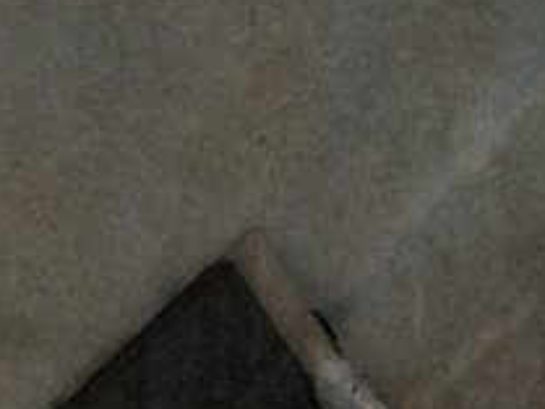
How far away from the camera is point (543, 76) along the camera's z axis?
3.674ft

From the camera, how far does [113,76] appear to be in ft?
2.80

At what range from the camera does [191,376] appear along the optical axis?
0.95 meters

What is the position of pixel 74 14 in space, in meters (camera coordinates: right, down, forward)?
(-0.116, -0.113, 0.817)

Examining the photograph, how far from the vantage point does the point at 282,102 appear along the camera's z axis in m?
0.95

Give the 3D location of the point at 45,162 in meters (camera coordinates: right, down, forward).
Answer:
(-0.139, -0.025, 0.847)

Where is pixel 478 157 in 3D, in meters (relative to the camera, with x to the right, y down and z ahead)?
(0.173, -0.040, 1.109)

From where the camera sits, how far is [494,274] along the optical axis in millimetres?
1191

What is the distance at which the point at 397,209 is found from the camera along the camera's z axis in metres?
1.07

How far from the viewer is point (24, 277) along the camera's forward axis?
873 mm

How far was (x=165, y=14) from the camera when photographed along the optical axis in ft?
2.81

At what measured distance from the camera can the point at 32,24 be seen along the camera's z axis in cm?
80.3
